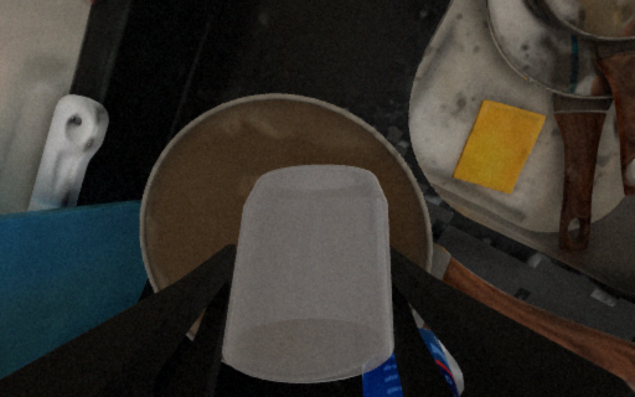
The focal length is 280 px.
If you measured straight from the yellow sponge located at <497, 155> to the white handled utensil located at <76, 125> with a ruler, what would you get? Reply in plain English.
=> Taking depth into account, the yellow sponge located at <497, 155> and the white handled utensil located at <76, 125> are 42.6 centimeters apart.
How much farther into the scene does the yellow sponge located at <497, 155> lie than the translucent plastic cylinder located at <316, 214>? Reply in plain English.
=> The yellow sponge located at <497, 155> is farther from the camera than the translucent plastic cylinder located at <316, 214> by 27.4 centimeters.
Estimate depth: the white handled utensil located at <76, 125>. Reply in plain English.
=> The camera is separated from the white handled utensil located at <76, 125> by 16.8 centimeters.
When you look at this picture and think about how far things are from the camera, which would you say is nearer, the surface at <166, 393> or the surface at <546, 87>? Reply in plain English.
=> Between the surface at <166, 393> and the surface at <546, 87>, the one closer to the camera is the surface at <166, 393>.
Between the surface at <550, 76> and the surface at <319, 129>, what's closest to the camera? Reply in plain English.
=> Between the surface at <319, 129> and the surface at <550, 76>, the nearer to the camera turns out to be the surface at <319, 129>.
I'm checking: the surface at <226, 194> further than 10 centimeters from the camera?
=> Yes
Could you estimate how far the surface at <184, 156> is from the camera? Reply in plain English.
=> Judging by eye, the surface at <184, 156> is 16.0 centimeters from the camera.
